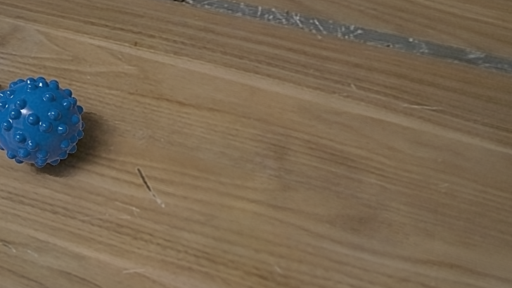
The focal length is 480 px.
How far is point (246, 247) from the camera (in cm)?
31.9
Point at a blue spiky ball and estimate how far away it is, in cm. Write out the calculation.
Location: (43, 126)
Edges: (35, 78), (38, 166)
Span in the image = √((38 - 35)² + (166 - 78)²) = 88 px
Actual span ≈ 6.0 cm
Distance from the camera = focal length · actual span / span in the image = 480 · 6.0 / 88 = 32.7 cm
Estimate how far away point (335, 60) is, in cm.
41.3
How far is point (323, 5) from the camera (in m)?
0.452
